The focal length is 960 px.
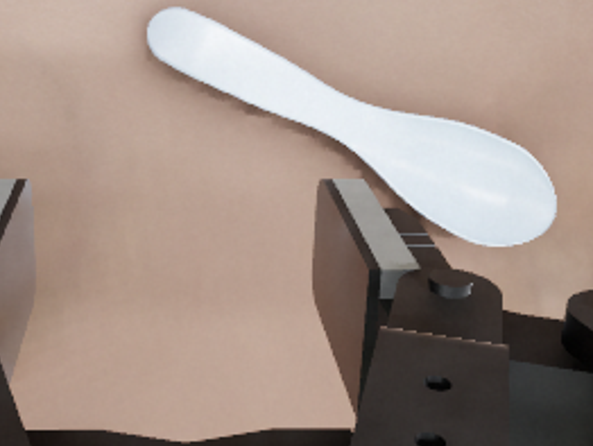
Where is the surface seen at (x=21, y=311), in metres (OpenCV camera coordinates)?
(-0.042, 0.013, 0.142)

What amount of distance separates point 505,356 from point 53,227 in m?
0.203

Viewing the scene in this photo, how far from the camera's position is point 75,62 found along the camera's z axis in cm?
26.2

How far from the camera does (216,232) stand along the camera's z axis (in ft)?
0.985

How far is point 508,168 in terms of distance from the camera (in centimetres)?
33.0

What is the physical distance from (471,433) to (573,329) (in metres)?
0.036

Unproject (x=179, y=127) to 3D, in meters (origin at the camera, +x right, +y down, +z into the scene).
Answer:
(-0.035, -0.028, 0.283)

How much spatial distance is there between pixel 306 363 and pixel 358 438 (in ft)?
0.842

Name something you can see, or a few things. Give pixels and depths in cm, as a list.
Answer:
- light blue spoon (442, 179): 32.8 cm

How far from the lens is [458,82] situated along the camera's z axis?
0.324m

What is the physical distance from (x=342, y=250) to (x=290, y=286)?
0.601 ft

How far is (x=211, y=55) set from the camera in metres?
0.264

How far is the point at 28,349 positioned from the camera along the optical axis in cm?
28.3

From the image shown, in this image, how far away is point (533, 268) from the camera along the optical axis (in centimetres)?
36.7

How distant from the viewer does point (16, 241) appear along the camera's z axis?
13.7cm
